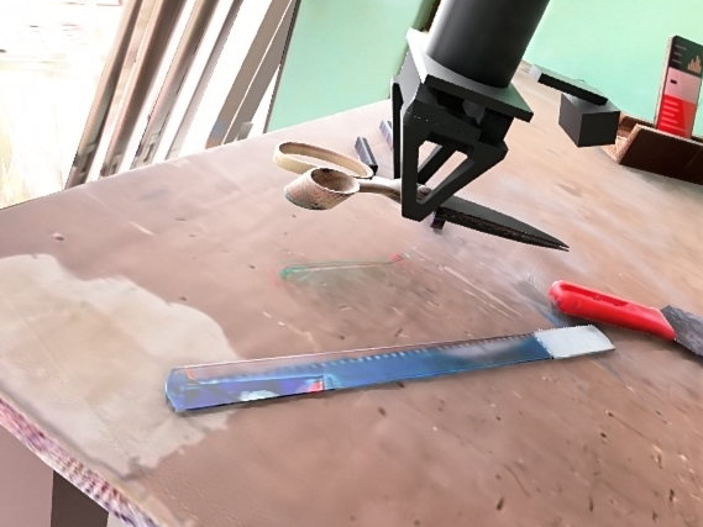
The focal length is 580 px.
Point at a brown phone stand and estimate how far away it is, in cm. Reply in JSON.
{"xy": [693, 159], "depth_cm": 88.6}
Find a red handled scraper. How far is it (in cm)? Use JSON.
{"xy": [699, 331], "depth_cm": 49.6}
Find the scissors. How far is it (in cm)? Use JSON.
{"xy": [337, 184], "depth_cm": 37.5}
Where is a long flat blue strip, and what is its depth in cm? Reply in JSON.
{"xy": [251, 375], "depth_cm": 28.3}
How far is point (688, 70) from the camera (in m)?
0.874
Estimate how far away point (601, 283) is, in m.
0.517
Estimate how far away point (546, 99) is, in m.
1.018
